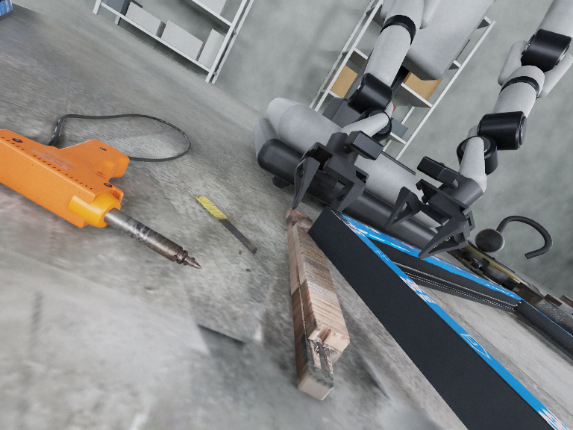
> Could you work out the distance between the scraper blade at (248, 244) and the brown wooden batten at (313, 332)?
[A] 28 cm [B] 15 cm
B
> Estimate, in the real 3D scene, the distance from the spot at (125, 174) to the spot at (233, 349).
[A] 25 cm [B] 38 cm [C] 57 cm
A
> what depth is the spot at (312, 191) at
[A] 21 cm [B] 12 cm [C] 64 cm [D] 36 cm
C
> From where this photo was taken, how far away is the spot at (7, 93)?
[A] 37 cm [B] 80 cm
A
> Which is the closer of the two, the brown wooden batten at (313, 332) or the spot at (386, 77)?
[A] the brown wooden batten at (313, 332) [B] the spot at (386, 77)
A
> What's the camera's distance to the scraper blade at (248, 244)?
[A] 37 cm [B] 17 cm
A
